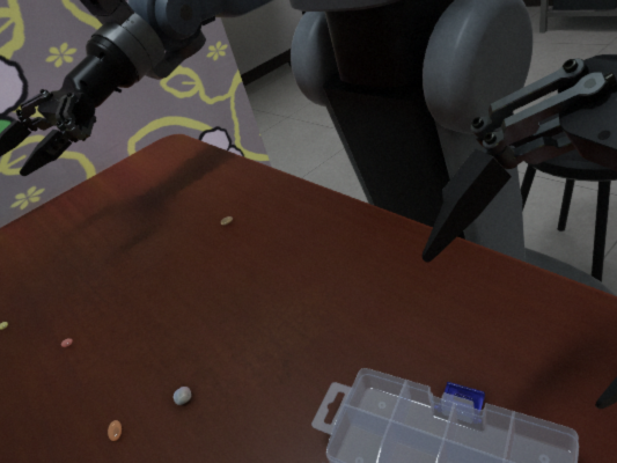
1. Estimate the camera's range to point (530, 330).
Approx. 352 mm.
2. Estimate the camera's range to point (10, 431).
Approx. 397 mm.
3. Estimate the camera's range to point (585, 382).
Approx. 311 mm.
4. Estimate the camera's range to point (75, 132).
Approx. 490 mm.
